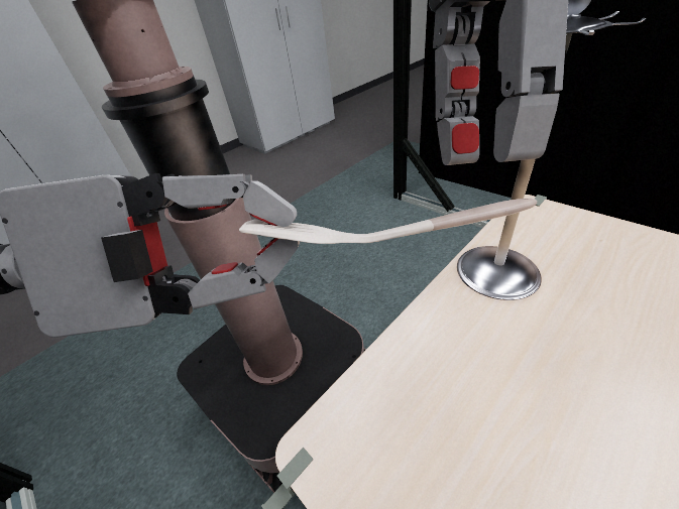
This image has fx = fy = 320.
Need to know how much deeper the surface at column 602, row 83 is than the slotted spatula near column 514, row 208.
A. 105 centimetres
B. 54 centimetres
A. 105 centimetres
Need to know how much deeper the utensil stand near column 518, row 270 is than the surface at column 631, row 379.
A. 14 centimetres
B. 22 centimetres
A. 14 centimetres
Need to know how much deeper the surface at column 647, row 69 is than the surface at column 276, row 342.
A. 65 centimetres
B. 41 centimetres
B. 41 centimetres
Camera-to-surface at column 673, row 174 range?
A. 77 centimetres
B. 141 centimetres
B. 141 centimetres
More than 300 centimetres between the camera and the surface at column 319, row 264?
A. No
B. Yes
A. No
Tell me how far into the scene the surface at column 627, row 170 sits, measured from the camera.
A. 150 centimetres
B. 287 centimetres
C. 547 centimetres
A. 150 centimetres
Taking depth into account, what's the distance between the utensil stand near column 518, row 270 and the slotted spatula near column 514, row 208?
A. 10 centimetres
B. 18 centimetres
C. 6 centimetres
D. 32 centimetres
D. 32 centimetres
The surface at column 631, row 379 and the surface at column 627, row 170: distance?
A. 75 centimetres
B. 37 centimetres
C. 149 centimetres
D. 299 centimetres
C. 149 centimetres
